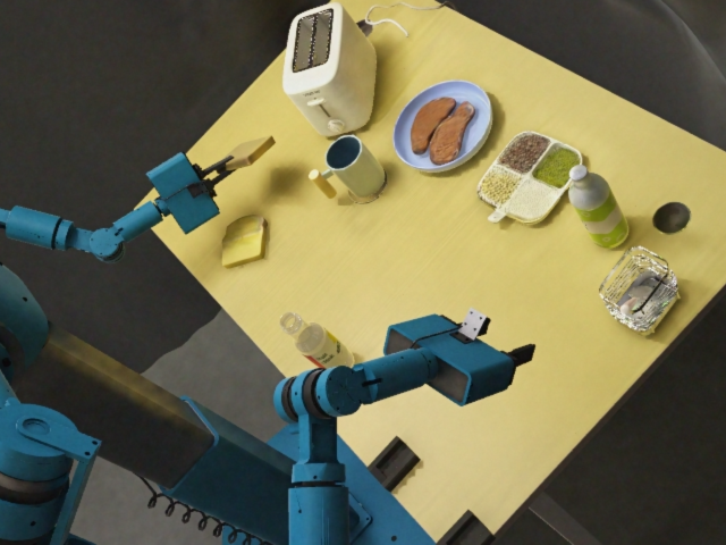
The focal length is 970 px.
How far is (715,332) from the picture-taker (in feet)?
7.419

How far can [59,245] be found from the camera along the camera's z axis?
1.948 meters

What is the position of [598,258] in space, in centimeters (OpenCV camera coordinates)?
(39.9, -2.4, 164.3)

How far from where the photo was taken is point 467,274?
175.1cm

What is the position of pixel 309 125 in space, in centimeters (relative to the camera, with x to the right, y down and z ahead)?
(-11.8, -32.2, 212.6)

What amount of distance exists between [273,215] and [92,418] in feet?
2.216

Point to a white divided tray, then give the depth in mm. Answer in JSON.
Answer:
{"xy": [514, 175], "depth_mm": 1778}

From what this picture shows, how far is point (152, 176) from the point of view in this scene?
191.2 centimetres

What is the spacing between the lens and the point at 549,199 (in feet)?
5.641

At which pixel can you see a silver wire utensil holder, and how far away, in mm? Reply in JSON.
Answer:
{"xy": [635, 323], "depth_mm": 1489}

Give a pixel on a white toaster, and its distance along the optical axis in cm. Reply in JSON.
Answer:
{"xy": [347, 68], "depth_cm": 195.9}

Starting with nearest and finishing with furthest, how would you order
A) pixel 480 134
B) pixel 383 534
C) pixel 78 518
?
pixel 480 134, pixel 383 534, pixel 78 518

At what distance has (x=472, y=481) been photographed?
1561mm

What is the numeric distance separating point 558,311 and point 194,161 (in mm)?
1001

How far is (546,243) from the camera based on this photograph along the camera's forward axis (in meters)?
1.704

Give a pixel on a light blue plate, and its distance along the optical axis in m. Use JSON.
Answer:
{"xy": [483, 107], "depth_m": 1.909}

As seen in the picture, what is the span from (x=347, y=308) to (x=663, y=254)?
23.10 inches

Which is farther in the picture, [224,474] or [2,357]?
[224,474]

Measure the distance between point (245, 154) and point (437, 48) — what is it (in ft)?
1.548

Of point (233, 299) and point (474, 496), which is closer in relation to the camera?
point (474, 496)

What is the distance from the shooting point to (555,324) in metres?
1.623
